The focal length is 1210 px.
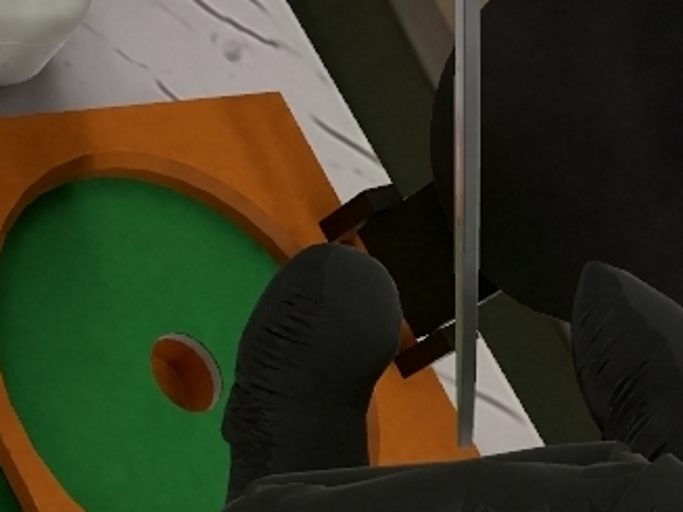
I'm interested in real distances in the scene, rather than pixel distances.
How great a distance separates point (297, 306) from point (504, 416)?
1.317ft

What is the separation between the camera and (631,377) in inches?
6.43

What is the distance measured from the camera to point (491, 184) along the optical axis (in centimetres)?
35.0

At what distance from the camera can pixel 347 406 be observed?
17.8 cm

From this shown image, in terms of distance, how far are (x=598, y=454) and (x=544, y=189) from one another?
24.5 centimetres

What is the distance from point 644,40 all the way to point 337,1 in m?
0.614

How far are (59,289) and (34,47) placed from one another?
136 millimetres

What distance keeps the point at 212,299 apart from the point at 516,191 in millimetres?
94

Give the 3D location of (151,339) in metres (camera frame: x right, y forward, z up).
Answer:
(-0.051, 0.335, -0.023)

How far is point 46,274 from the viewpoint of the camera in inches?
12.65

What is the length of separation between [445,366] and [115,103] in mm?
186

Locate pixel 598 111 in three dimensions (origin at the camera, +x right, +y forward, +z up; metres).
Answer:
(0.071, 0.333, 0.040)

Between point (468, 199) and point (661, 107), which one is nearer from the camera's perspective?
point (468, 199)

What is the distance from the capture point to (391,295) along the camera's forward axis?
0.578 ft

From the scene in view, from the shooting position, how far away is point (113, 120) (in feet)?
1.157

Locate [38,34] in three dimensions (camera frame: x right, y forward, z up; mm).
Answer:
(-102, 422, 75)

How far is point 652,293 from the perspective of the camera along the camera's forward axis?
172 millimetres

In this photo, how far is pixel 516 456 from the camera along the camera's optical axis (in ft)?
0.352

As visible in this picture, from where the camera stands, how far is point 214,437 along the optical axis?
33.4 cm
